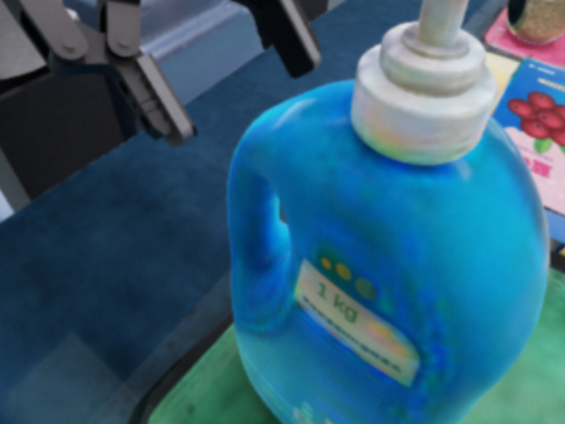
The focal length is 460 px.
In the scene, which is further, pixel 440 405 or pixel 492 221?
pixel 440 405

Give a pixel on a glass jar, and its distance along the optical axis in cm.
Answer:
[555,15], 52.2 cm

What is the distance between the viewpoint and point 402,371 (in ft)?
0.471

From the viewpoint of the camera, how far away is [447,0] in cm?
9.2

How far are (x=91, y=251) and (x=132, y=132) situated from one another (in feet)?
1.230

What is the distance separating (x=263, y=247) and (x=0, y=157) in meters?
0.458

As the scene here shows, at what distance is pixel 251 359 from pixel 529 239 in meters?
0.172

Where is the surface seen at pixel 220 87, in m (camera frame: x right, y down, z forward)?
(-0.070, -0.143, 0.506)

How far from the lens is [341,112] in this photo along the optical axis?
0.129m

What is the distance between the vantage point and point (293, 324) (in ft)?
0.591

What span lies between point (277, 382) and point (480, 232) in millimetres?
157

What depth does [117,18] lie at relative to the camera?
170 millimetres

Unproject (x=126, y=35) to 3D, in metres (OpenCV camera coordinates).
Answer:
(-0.060, -0.068, 0.171)

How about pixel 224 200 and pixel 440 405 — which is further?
pixel 224 200

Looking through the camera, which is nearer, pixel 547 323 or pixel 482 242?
pixel 482 242

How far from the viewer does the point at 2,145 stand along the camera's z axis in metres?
0.518

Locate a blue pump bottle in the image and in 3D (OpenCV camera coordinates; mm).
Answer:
[389,294], at (29, 22, 126)

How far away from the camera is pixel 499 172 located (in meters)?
0.116

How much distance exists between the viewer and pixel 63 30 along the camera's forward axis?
0.162m
